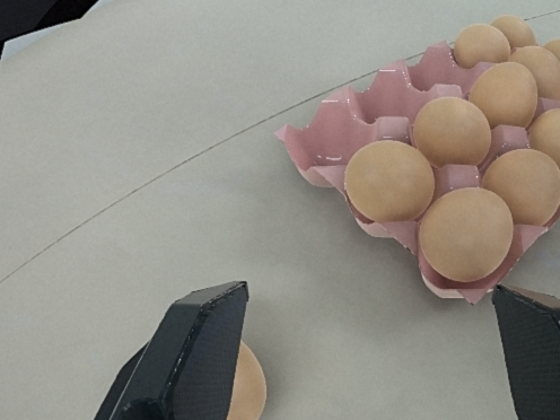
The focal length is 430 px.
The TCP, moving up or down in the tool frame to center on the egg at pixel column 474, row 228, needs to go 1.1 cm down.
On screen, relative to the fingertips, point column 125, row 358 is lower.
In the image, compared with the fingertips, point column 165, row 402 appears lower.
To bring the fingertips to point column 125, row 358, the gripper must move 12.0 cm left, 8.0 cm down and 5.5 cm forward.
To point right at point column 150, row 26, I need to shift 21.9 cm left and 9.2 cm up.
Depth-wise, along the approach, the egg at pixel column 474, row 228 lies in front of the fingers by 6.4 cm.
